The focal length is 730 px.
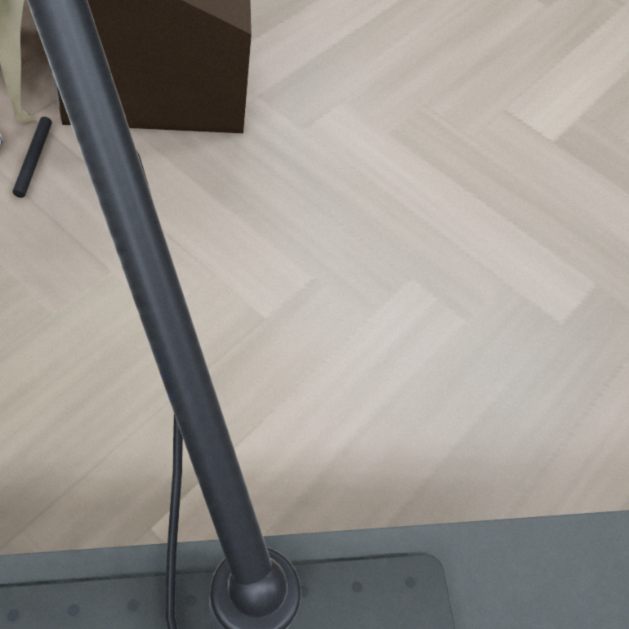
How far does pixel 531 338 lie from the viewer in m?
1.473

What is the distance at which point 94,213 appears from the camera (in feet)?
4.843

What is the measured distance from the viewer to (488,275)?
1538 mm

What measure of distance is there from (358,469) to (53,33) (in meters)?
1.113

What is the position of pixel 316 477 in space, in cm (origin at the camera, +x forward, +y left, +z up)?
(126.0, -0.3, -28.2)

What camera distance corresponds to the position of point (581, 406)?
1409mm

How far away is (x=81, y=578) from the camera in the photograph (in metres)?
0.389

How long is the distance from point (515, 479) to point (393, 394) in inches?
10.25

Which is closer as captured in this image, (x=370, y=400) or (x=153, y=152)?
(x=370, y=400)

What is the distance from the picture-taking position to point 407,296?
4.863 feet

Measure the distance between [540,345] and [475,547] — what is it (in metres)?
1.100

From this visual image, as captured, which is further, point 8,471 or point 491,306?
point 491,306

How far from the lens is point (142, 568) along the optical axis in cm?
39.6

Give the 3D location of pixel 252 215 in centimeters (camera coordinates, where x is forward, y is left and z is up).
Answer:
(153.1, 12.9, 20.8)

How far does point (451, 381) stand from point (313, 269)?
1.154 ft

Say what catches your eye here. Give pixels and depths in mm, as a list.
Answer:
- black tube [26,180]: 1466 mm

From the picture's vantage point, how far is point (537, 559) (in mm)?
431
